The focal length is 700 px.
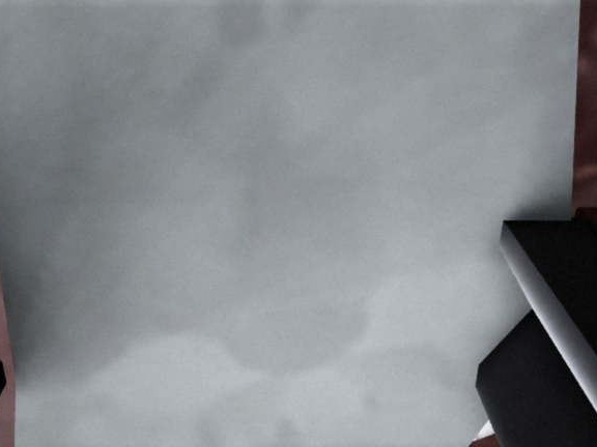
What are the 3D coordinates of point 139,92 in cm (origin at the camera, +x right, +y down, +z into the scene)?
(-1.4, -1.1, 6.0)

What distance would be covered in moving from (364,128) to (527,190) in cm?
1.7

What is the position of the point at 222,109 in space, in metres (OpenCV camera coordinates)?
(-0.007, -0.010, 0.061)

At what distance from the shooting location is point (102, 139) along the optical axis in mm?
62

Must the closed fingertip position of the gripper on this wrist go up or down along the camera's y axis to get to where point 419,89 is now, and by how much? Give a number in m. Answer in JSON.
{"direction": "up", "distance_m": 0.019}

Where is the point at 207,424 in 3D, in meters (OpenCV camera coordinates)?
(-0.010, 0.022, 0.077)

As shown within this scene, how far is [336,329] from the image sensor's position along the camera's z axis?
7.2 centimetres

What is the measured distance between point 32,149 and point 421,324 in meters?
0.04

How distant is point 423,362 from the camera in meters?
0.07

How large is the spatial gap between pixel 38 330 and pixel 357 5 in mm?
44

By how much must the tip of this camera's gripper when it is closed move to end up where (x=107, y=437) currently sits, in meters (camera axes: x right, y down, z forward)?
(-0.015, 0.017, 0.002)

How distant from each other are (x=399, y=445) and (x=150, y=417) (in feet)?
0.09

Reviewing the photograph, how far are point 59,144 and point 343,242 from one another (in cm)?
2.8

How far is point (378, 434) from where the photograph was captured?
7.9 centimetres

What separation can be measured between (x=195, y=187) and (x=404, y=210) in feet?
0.07

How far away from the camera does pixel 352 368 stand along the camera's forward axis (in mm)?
75

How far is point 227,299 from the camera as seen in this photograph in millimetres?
70

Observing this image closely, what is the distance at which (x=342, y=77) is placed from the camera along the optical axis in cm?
6.0

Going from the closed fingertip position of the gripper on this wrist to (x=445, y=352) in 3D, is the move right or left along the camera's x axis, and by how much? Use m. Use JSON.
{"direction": "right", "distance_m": 0.022}

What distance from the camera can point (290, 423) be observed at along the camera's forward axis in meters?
0.08

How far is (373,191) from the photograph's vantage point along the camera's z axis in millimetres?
66

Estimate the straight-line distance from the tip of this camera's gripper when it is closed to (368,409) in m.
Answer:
0.02
